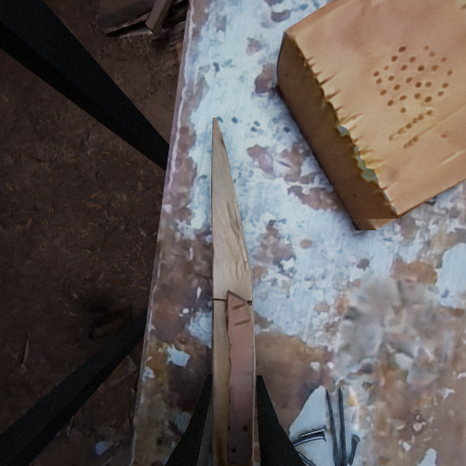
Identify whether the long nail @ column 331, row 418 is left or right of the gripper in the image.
right
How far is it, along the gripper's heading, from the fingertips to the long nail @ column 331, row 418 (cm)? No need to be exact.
2
